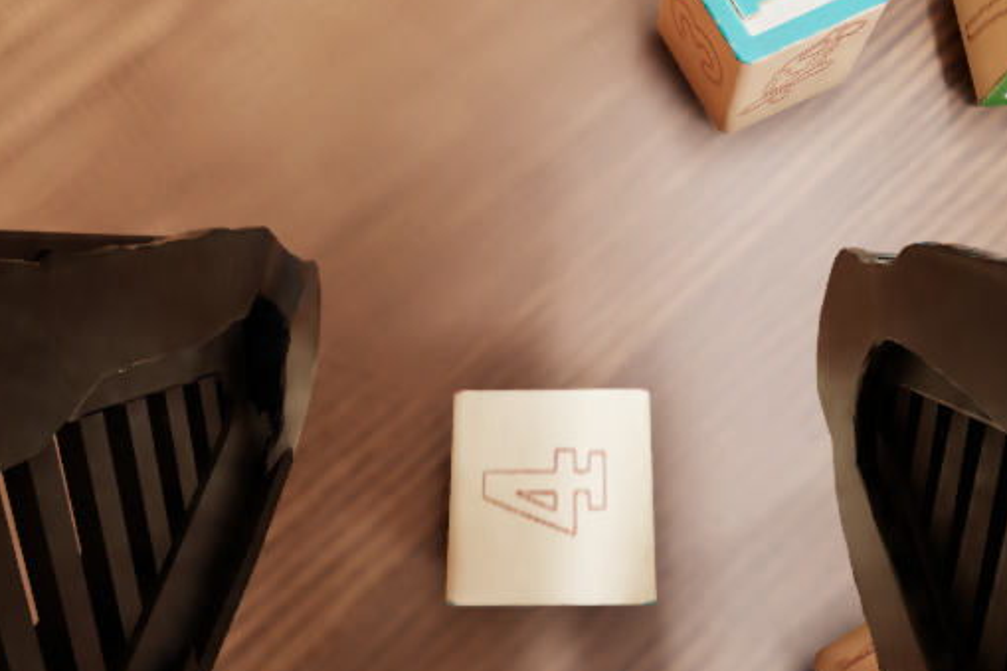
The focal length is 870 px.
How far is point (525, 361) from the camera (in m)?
0.16
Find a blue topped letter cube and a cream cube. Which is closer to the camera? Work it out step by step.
Blue topped letter cube: pixel (804, 8), depth ≈ 15.3 cm
Cream cube: pixel (511, 543), depth ≈ 12.5 cm
Compare the depths: 12.5 < 15.3
Closer: cream cube
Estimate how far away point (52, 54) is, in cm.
18.8
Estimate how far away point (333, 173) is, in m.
0.18
